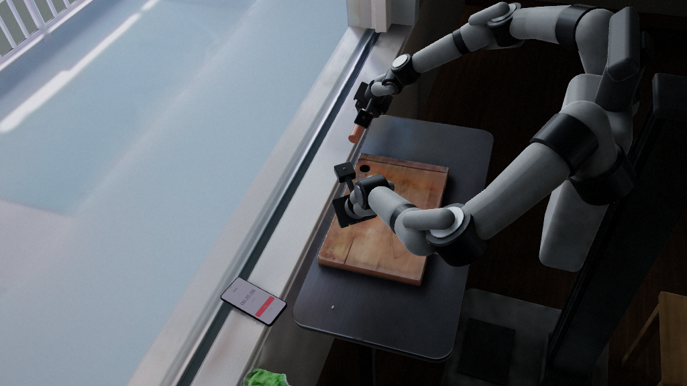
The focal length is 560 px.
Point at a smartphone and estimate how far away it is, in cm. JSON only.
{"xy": [241, 295], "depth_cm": 135.6}
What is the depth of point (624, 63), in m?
0.873
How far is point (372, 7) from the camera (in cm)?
213.9
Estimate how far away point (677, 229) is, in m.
2.300
